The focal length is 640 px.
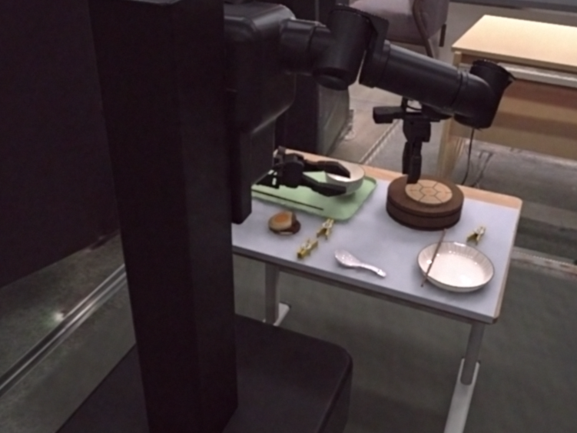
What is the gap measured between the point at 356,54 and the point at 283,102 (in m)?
0.183

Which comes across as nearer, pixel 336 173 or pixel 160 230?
pixel 160 230

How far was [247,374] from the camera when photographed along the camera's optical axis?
1.674 meters

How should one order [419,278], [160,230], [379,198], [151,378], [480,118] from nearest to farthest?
[160,230] → [480,118] → [151,378] → [419,278] → [379,198]

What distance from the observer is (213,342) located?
4.430 feet

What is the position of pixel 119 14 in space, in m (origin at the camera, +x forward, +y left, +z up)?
(0.944, 0.253, 0.301)

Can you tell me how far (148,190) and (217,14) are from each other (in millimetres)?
318

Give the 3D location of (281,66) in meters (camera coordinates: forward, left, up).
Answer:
(1.195, 0.013, 0.283)

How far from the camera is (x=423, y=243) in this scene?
1.655 m

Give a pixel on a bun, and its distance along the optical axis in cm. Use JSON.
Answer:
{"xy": [286, 218], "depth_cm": 168.4}

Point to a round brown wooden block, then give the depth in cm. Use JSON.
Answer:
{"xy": [446, 216], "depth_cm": 168.1}

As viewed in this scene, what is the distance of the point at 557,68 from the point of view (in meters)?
2.643

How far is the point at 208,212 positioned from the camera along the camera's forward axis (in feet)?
3.885

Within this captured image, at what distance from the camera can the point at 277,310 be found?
2315 mm

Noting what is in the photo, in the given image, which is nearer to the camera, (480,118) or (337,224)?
(480,118)

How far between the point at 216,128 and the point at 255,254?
21.70 inches

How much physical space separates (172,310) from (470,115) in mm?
686

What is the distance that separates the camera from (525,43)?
2869 millimetres

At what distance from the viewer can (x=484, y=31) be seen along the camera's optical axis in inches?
119.45
